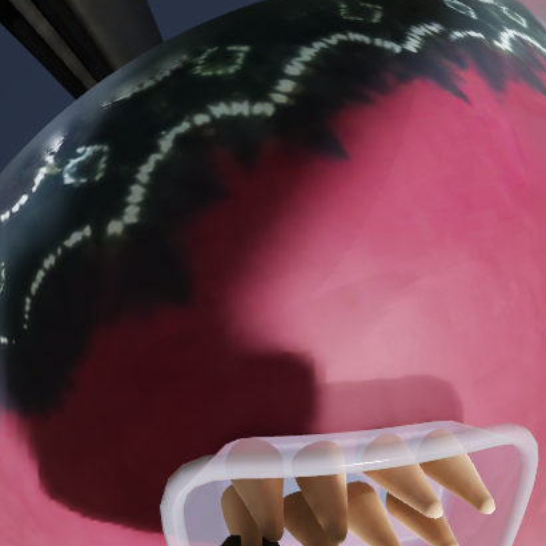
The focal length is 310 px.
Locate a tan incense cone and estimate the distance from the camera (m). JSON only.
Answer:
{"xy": [362, 520], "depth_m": 0.067}

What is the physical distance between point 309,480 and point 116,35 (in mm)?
415

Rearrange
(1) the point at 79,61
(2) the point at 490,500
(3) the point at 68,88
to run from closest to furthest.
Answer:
(2) the point at 490,500, (1) the point at 79,61, (3) the point at 68,88

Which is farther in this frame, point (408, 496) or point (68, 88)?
point (68, 88)

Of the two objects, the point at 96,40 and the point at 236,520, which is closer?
the point at 236,520

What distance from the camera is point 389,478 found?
6.9 centimetres

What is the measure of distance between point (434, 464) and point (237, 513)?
0.214ft

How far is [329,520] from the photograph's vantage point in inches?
2.17

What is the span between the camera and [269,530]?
51mm

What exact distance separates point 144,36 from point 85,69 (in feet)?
0.270

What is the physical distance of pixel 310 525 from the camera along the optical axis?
0.066 m

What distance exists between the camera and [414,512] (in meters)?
0.068

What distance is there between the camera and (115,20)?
0.230 metres

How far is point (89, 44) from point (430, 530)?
1.417 feet

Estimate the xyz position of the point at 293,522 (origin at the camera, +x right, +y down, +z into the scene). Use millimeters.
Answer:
(7, 74, 70)

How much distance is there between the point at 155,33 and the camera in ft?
1.011

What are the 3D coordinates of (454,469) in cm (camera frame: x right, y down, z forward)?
(5.6, 5.6, 6.7)

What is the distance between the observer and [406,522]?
0.227 ft
